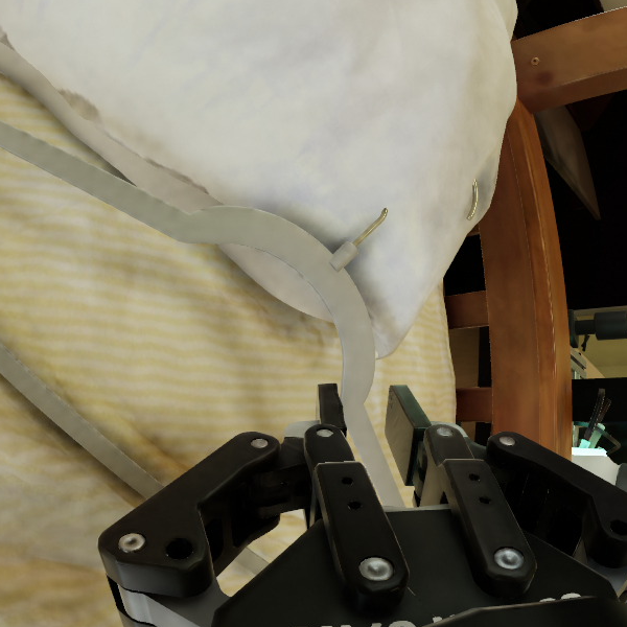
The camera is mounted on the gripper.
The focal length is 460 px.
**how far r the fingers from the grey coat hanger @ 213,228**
about 3.7 inches

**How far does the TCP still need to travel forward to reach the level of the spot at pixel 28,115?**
about 3.0 inches

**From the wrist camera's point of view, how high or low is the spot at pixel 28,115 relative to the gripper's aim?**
up 5.4 inches

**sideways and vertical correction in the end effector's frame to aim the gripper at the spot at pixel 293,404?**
left 1.0 inches, then down 1.8 inches

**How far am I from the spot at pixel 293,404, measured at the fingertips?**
about 4.5 inches

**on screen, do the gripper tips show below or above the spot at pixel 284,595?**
above

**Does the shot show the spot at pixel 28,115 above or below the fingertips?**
above

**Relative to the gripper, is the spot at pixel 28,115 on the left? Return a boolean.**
true

